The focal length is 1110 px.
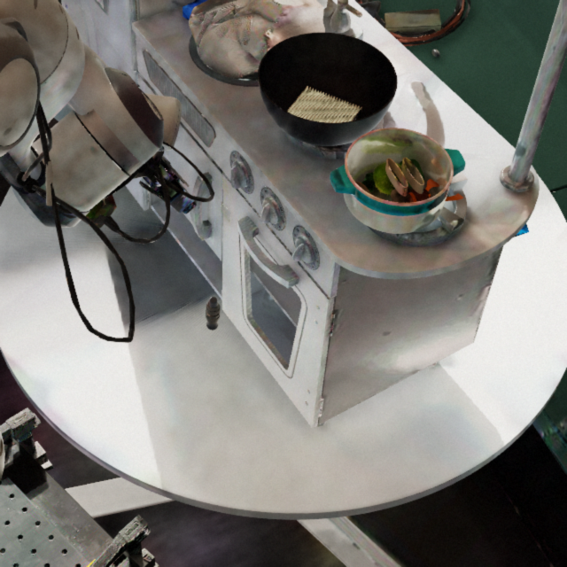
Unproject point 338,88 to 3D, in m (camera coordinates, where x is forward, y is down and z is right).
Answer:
(1.431, -0.251, 0.071)

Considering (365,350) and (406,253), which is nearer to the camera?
(406,253)

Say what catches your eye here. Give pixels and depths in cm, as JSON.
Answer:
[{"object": "thin beige ring", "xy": [407, 167], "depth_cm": 129.4}, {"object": "beige oval ring", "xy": [391, 175], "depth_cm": 128.6}, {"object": "sink basin", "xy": [205, 68], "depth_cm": 148.9}]

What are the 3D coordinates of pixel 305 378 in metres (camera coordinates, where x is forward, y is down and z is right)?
(1.538, 0.131, 0.030)

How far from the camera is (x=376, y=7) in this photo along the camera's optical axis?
2815mm

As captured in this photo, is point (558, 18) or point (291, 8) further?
point (291, 8)

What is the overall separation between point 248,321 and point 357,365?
19.6 cm

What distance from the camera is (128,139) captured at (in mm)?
1209

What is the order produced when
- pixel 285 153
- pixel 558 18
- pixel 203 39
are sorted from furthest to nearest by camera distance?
pixel 203 39 → pixel 285 153 → pixel 558 18

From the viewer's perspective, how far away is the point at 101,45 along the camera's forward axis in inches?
66.95

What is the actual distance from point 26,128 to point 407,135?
561 mm

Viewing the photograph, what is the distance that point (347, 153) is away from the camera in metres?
1.276

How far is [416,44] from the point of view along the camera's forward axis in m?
2.753

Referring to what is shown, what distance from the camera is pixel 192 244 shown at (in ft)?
5.878

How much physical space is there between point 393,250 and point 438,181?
100mm

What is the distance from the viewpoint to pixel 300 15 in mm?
1481

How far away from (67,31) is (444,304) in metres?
0.743

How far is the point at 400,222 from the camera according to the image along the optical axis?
1.256m
